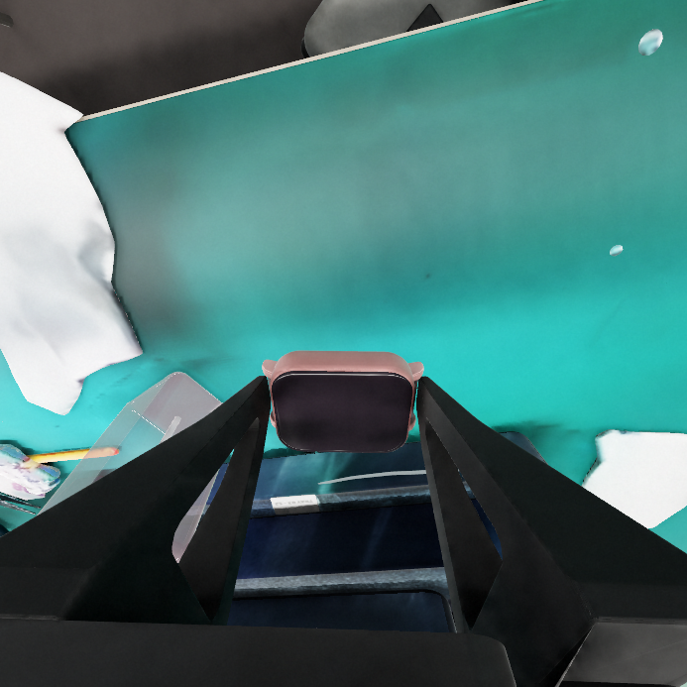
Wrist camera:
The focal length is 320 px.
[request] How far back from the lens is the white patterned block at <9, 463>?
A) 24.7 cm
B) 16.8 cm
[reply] A)
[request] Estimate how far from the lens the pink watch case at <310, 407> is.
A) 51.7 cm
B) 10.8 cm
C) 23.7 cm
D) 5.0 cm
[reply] B)
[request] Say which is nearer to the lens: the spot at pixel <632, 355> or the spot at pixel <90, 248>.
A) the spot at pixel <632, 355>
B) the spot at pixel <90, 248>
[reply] B)
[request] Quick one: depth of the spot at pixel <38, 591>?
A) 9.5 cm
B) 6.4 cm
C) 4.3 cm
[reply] C)
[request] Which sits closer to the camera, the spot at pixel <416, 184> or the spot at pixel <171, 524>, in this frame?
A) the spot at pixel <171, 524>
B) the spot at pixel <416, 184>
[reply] A)
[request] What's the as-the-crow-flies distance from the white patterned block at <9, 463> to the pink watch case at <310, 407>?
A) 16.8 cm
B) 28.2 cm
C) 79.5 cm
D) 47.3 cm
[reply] B)
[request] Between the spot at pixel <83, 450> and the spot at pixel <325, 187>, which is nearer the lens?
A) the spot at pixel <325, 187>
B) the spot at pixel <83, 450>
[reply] A)
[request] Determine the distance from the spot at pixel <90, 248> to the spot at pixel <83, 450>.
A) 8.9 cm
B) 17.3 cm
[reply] B)
